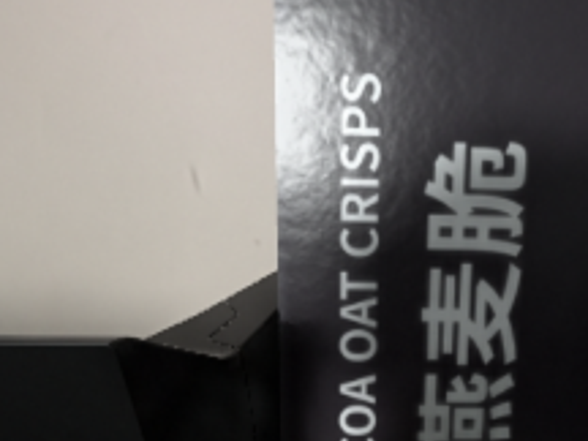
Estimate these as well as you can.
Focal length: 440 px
range to the surface at <9, 85> (cm): 26
depth reading for the black snack box near <396, 347> (cm): 7
range to the surface at <4, 126> (cm): 26
camera-nearest of the surface at <556, 4> and the surface at <249, 170>: surface at <556, 4>
distance camera to the surface at <472, 265> (cm): 7
